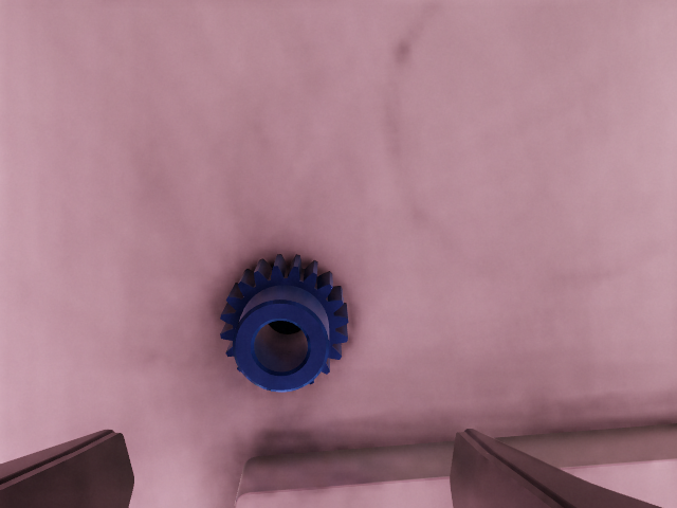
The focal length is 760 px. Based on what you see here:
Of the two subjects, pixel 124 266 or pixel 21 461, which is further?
pixel 124 266

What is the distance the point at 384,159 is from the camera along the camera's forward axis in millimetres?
134

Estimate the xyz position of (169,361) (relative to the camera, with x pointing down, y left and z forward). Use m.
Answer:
(0.020, 0.031, 0.140)

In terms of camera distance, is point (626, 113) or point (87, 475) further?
point (626, 113)

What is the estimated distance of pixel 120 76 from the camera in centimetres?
13.0

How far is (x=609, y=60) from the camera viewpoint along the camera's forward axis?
0.131 m

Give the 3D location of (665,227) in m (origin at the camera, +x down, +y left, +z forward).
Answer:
(-0.005, -0.059, 0.137)

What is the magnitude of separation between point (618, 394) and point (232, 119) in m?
0.088

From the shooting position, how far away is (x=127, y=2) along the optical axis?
0.128m

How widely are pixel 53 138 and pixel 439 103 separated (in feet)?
0.222

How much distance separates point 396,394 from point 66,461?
7.0 cm

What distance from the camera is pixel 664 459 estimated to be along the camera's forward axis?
0.131 metres

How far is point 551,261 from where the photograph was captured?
13.8cm

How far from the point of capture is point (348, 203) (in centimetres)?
13.5

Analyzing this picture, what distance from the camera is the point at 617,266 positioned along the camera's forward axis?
0.453 ft

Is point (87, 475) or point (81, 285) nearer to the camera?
point (87, 475)

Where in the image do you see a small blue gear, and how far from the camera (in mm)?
(253, 349), 119 mm

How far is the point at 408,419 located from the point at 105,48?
86mm
